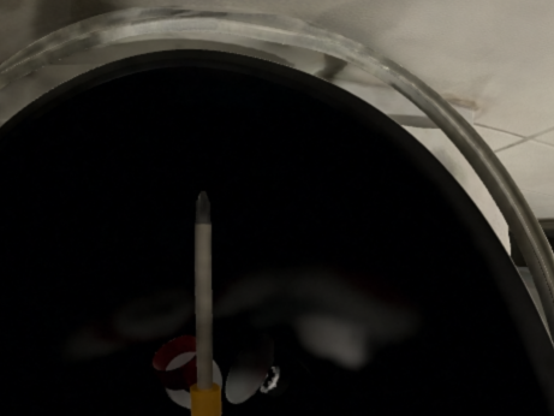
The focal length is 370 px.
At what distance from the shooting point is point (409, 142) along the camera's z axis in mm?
152

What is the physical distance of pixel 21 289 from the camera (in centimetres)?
16.7

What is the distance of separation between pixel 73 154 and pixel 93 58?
0.351 feet

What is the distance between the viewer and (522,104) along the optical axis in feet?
0.758

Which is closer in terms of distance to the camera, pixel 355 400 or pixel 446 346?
pixel 446 346

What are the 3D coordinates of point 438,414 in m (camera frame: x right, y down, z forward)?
(0.084, 0.101, 0.156)

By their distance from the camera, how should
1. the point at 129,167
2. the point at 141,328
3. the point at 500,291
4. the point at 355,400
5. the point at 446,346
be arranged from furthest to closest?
the point at 141,328, the point at 355,400, the point at 129,167, the point at 446,346, the point at 500,291

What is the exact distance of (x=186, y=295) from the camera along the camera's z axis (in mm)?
296

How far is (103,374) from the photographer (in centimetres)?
27.0

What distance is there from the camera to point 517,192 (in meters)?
0.128

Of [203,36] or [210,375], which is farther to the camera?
[203,36]

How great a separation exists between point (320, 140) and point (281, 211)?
0.059 m

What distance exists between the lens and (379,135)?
0.510 ft

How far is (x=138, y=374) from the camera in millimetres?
318

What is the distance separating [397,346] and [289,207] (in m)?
0.102

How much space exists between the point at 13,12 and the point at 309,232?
228mm

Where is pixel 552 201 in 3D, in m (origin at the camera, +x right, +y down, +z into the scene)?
(0.489, -0.016, 0.536)

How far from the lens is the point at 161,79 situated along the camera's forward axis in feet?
0.574

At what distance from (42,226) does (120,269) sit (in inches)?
3.04

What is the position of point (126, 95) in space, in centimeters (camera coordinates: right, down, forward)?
(-7.5, -5.8, 17.3)

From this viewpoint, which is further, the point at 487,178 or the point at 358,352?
the point at 358,352

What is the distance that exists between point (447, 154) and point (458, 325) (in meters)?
0.130

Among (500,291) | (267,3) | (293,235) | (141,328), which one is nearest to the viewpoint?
(500,291)
